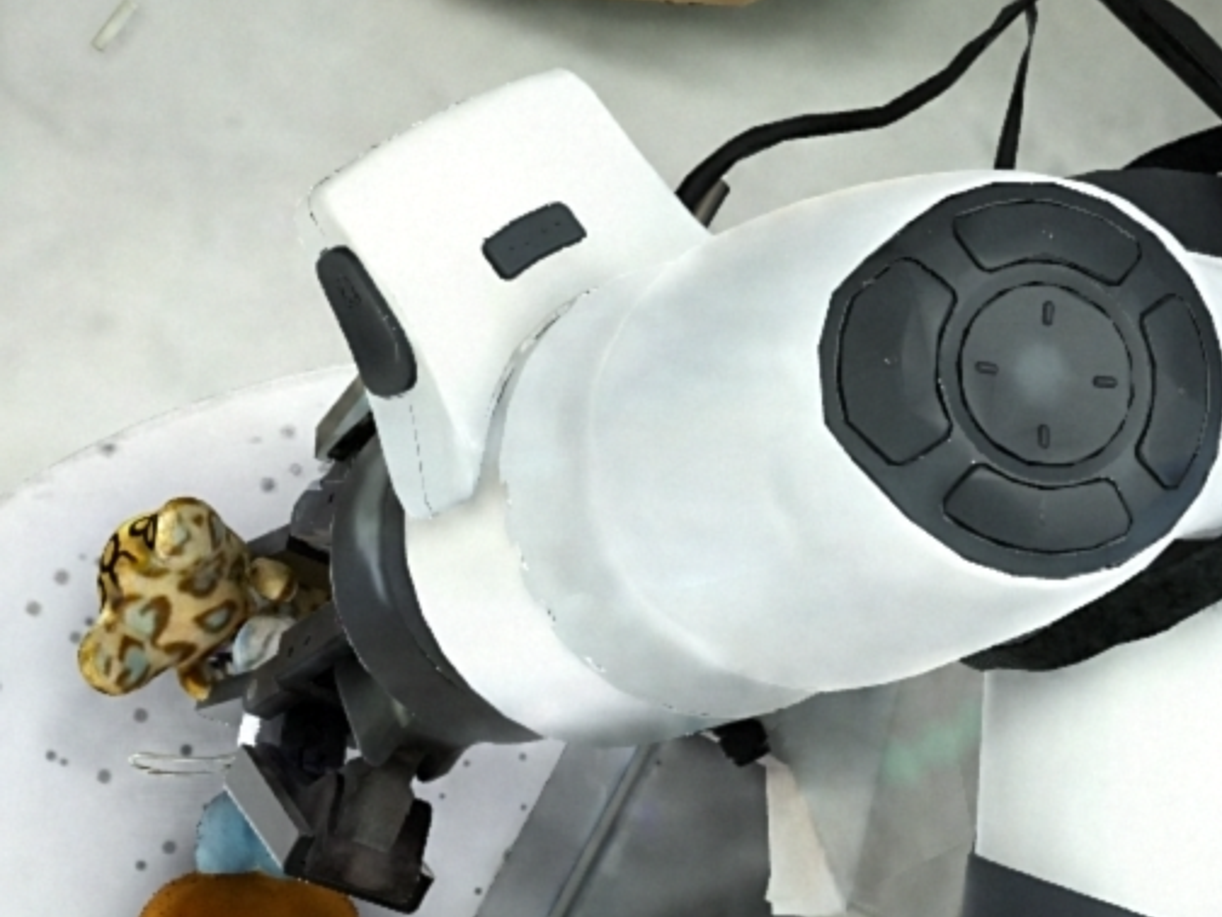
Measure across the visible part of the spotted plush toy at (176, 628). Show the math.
Real size ≈ 4.2 cm
Opposite edges: (128, 693), (242, 540)
Size in pixels = √((242 − 128)² + (693 − 540)²) = 191 px
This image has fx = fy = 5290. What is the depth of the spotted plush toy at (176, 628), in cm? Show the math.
Depth = focal length × real size / size in pixels = 5290 × 4.2 / 191 = 116.3 cm
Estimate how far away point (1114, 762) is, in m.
0.95
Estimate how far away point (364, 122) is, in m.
1.82
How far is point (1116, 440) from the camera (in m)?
0.90
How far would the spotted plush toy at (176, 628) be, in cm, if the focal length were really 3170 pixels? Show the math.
Depth = focal length × real size / size in pixels = 3170 × 4.2 / 191 = 69.7 cm
